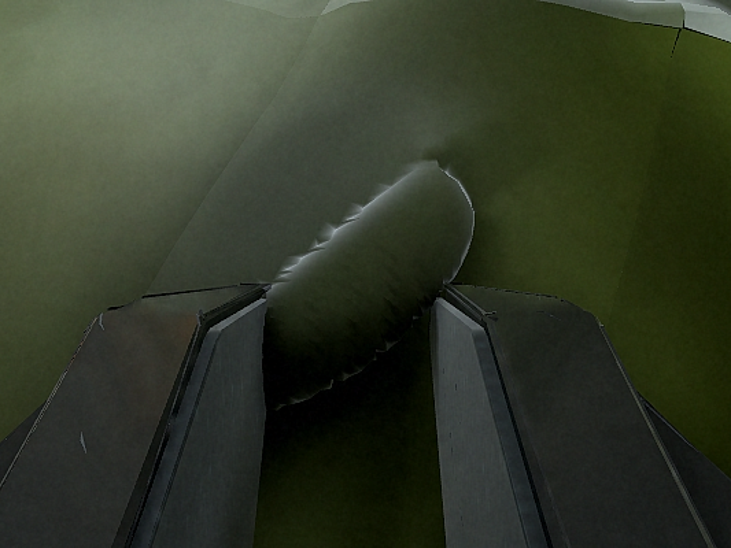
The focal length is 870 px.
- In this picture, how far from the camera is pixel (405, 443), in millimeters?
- 89 mm
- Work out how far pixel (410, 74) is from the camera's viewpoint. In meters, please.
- 0.116 m
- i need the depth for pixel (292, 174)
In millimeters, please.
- 108 mm
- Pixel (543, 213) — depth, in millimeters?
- 98 mm
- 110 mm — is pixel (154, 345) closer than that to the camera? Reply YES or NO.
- YES
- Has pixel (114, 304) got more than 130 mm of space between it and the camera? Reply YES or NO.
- NO
